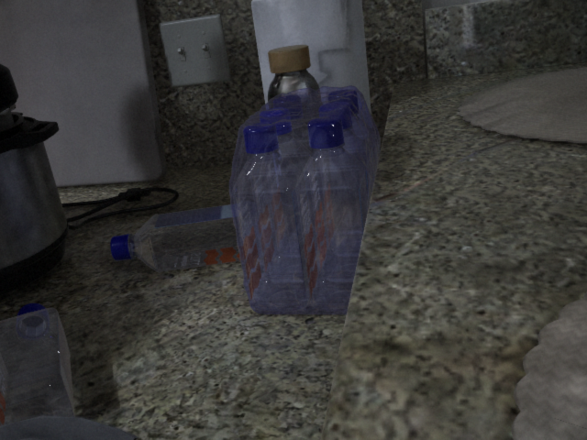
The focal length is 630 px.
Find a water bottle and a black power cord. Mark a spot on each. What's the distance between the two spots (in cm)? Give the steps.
Water bottle: pixel (178, 238), depth ≈ 74.2 cm
Black power cord: pixel (131, 194), depth ≈ 102.8 cm
Gap across the image ≈ 12.3 cm
Depth gap = 102.8 - 74.2 = 28.6 cm
Total distance = sqrt(gap across the image^2 + depth gap^2) = sqrt(12.3^2 + 28.6^2) = 31.1 cm
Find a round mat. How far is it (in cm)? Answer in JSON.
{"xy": [559, 115], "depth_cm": 69.1}
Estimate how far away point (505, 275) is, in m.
0.396
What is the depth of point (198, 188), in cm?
106.1
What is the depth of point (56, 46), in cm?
111.9
